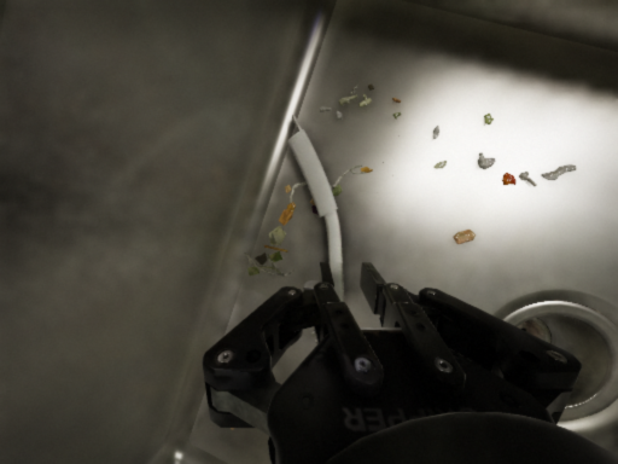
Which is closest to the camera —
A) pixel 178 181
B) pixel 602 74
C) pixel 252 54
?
pixel 178 181

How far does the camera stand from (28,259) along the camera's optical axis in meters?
0.07

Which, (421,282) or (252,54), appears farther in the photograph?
(421,282)

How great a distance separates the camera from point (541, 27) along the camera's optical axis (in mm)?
169

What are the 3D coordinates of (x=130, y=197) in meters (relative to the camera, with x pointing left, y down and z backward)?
(0.081, -0.016, -0.097)

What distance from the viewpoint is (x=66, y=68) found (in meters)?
0.06

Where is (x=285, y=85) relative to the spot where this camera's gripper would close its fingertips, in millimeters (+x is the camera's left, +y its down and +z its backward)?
(49, -165, -22)

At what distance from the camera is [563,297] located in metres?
0.19

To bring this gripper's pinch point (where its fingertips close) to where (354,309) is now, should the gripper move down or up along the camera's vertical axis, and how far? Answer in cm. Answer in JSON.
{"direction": "down", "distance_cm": 4.4}

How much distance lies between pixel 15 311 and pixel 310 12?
265mm

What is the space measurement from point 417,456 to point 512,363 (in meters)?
0.07

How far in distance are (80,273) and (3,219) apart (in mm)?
33

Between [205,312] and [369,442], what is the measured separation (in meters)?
0.21

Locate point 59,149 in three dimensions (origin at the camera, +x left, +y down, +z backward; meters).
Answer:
(0.080, -0.027, -0.069)

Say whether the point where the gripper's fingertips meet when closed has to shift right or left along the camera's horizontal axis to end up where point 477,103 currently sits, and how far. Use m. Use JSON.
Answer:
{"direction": "right", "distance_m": 0.115}

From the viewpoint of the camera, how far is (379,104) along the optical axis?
0.19m

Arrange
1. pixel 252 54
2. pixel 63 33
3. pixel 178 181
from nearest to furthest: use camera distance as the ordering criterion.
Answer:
pixel 63 33 < pixel 178 181 < pixel 252 54

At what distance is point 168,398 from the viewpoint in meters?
0.20

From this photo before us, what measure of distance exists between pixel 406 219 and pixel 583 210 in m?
0.14

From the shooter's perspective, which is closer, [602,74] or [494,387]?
[494,387]

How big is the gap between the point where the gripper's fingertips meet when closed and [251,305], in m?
0.11

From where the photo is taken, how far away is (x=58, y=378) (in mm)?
95

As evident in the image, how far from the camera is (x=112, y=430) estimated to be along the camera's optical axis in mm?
143

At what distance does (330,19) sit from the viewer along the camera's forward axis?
0.629 feet

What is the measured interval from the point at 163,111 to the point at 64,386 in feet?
0.44

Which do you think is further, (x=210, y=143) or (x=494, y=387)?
(x=210, y=143)

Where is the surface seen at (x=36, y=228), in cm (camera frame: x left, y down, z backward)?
(9.0, -0.1, -7.0)
